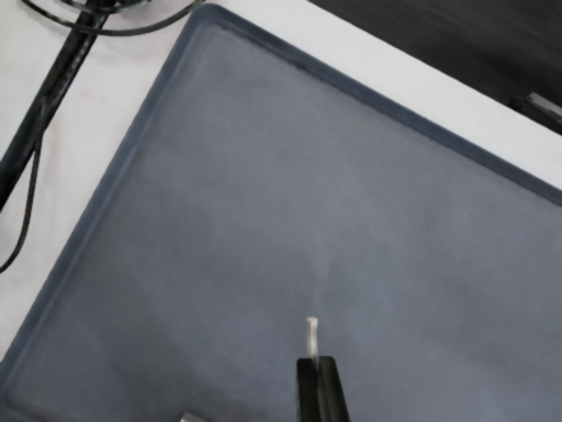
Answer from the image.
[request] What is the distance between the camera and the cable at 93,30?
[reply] approx. 11.2 inches
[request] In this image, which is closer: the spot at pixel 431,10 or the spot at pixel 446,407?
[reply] the spot at pixel 446,407
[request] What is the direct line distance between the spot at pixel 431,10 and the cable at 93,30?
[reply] approx. 59.2 inches
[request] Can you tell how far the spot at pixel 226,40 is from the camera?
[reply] approx. 12.7 inches
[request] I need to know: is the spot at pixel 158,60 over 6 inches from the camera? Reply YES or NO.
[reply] YES
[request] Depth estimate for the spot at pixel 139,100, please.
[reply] approx. 12.5 inches
